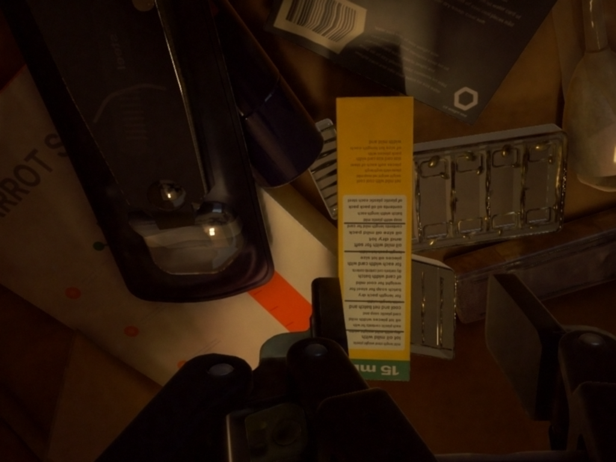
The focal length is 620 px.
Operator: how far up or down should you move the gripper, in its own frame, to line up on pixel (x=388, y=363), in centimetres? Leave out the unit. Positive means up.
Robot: -4.4
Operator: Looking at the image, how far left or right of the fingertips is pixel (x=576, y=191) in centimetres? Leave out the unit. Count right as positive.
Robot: +10.5
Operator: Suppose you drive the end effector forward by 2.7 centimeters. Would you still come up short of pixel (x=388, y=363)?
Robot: Yes
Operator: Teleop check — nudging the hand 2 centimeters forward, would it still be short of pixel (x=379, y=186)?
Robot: Yes
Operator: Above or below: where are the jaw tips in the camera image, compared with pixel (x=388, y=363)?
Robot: Above
